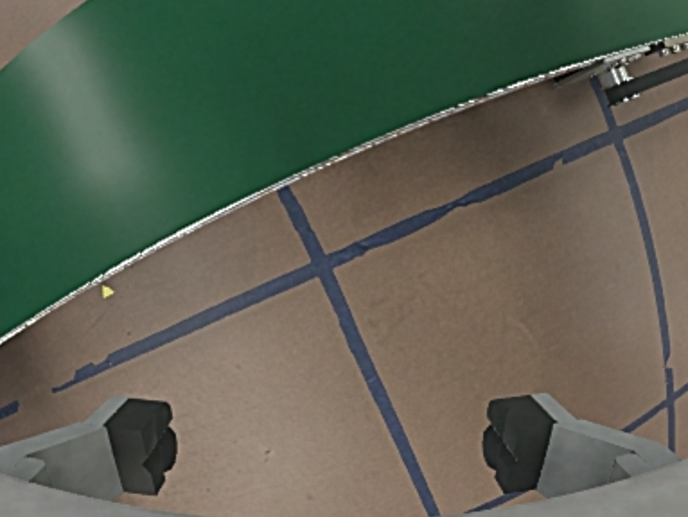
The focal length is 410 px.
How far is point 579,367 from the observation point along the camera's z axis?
0.271 meters

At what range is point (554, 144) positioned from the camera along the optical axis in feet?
0.826

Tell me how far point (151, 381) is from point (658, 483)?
0.985 ft

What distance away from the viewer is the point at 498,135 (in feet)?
0.824

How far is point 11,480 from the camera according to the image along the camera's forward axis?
0.123ft

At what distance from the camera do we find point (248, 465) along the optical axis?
10.92 inches

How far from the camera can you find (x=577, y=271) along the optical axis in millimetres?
263

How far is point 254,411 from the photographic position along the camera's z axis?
10.70 inches

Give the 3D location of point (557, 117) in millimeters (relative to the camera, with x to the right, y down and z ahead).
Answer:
(149, -98, 250)

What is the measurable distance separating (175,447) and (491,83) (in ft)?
0.640

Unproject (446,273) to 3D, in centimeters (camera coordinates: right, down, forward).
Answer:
(6.6, 1.0, 26.2)

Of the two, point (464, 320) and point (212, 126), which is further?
point (464, 320)

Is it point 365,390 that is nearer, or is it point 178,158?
point 178,158

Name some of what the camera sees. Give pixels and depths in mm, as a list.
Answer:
- green conveyor belt [313,54]: 178 mm

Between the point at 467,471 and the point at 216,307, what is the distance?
22.5 cm

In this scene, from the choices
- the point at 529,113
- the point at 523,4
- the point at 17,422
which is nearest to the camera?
the point at 523,4

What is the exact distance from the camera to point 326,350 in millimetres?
267

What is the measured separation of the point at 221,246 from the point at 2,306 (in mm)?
149
